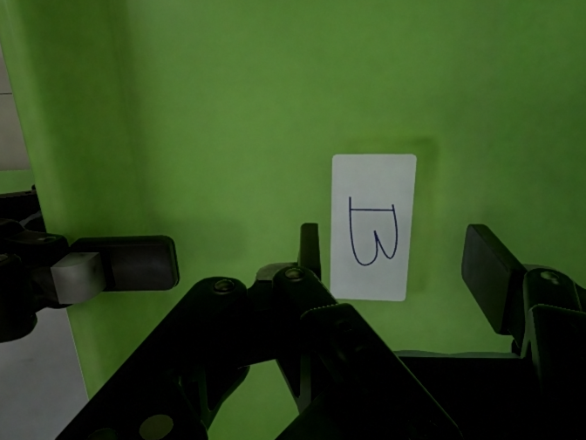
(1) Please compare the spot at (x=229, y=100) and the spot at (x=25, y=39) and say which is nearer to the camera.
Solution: The spot at (x=25, y=39)
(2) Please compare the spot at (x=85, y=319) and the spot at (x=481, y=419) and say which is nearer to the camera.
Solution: The spot at (x=481, y=419)
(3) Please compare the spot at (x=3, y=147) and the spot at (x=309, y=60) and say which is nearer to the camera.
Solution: The spot at (x=309, y=60)
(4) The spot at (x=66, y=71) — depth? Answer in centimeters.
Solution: About 17.0 cm
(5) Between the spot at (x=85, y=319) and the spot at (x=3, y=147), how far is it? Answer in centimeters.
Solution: About 96.3 cm
